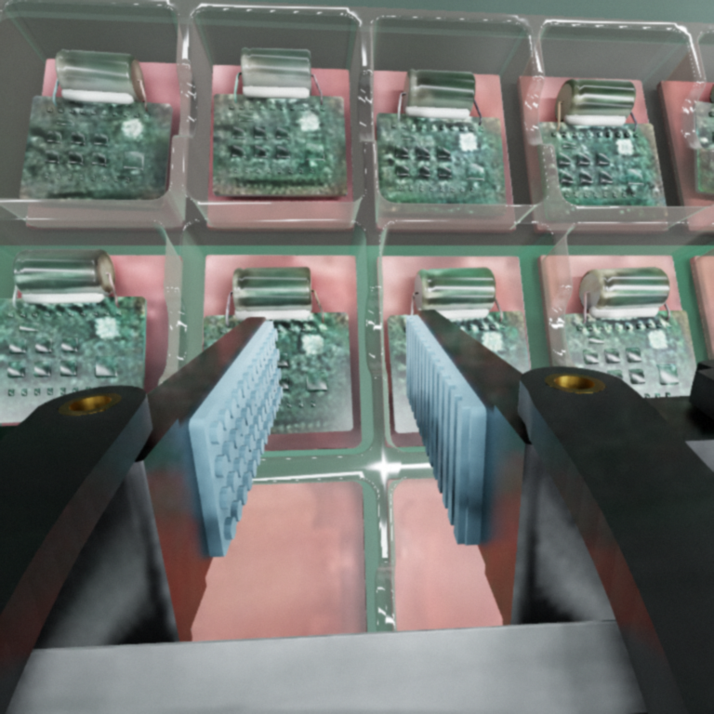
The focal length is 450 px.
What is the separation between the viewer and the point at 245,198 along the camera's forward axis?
180 mm

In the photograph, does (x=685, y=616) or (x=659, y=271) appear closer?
(x=685, y=616)

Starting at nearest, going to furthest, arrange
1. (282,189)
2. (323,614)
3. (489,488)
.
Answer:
1. (489,488)
2. (323,614)
3. (282,189)

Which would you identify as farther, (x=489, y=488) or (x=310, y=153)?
(x=310, y=153)

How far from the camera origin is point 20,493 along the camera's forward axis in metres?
0.033

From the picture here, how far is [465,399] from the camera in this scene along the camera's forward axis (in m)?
0.062

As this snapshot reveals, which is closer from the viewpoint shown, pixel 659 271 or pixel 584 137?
pixel 659 271

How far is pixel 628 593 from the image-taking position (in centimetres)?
2.4

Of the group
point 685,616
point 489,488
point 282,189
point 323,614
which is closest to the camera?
point 685,616

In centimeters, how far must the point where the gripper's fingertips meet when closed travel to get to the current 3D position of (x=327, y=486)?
6.3

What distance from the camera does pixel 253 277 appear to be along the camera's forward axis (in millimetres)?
156

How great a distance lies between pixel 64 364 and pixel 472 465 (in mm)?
149

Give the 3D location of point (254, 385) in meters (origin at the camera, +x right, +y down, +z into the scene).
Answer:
(-0.020, 0.006, 0.090)

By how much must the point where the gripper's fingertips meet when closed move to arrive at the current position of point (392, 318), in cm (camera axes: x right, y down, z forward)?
(1.7, -1.5, 5.0)

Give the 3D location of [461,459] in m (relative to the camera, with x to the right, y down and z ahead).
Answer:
(0.014, 0.014, 0.062)

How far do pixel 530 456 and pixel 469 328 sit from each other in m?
0.126

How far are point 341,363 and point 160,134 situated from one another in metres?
0.114

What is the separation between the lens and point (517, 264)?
183 mm

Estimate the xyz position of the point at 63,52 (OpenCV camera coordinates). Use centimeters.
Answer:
(-10.9, -11.3, 16.8)

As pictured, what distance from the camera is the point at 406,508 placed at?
0.161 m

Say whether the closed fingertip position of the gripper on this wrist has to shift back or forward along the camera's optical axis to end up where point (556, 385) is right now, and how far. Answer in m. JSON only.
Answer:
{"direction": "back", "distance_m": 0.069}

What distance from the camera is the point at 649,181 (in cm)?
18.9

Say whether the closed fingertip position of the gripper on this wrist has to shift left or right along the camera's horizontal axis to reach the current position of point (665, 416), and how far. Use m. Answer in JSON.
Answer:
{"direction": "right", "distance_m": 0.038}

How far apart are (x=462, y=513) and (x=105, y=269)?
150 millimetres

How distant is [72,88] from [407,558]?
0.695 feet

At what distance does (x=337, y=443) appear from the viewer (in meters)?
0.164

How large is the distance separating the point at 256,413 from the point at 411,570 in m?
0.099
